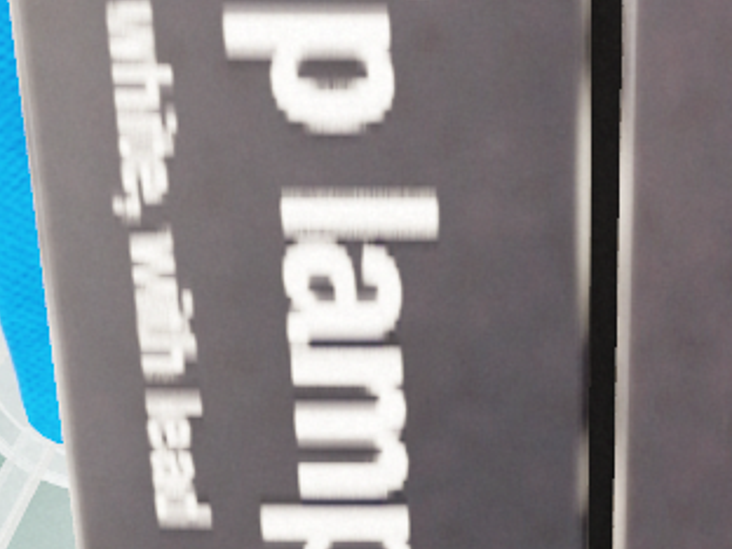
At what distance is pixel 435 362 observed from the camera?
75 mm

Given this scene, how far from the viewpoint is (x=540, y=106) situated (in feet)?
0.23

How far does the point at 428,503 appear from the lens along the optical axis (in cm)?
7.8

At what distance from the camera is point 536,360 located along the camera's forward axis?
0.07 metres

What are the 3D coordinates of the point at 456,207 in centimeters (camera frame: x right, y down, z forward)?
(0.3, -0.2, 7.3)

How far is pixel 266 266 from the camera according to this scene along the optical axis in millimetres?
74

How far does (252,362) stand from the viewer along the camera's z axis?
0.08 m

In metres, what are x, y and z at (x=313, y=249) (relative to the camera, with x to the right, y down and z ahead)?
(-0.002, -0.001, 0.074)

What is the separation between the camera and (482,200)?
0.07m

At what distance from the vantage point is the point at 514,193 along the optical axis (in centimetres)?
7.3

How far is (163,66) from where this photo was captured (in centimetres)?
7.2
